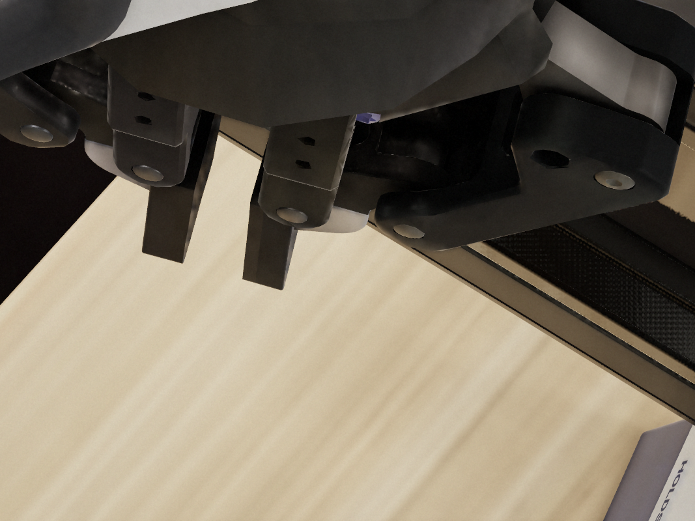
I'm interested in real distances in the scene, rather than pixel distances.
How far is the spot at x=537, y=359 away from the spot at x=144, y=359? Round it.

16 centimeters

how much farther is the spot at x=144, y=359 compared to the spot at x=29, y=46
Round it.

81 centimeters

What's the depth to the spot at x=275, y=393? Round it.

113 centimeters

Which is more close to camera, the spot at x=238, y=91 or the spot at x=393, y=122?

The spot at x=238, y=91

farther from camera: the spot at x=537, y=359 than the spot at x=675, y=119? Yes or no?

Yes

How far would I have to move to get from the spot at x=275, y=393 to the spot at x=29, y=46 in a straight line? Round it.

82 centimeters

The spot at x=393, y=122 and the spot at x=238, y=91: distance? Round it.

10 centimeters

